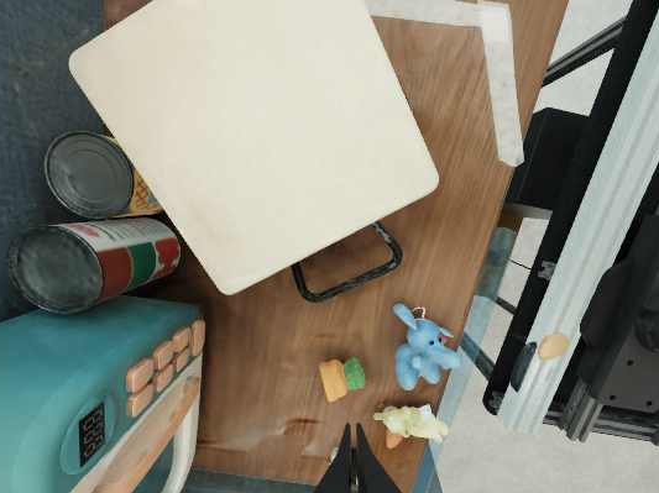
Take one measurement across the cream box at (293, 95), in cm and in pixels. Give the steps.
Real size ~ 14.7 cm
Opposite edges: (139, 175), (384, 49)
Size in the image = sqrt((384 - 139)**2 + (175 - 49)**2) = 276 px
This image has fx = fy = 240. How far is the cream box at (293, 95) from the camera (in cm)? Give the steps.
Distance = focal length * real size / size in the image = 240 * 14.7 / 276 = 12.8 cm
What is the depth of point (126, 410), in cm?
16.2
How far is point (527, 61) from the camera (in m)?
0.211
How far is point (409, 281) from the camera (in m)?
0.251
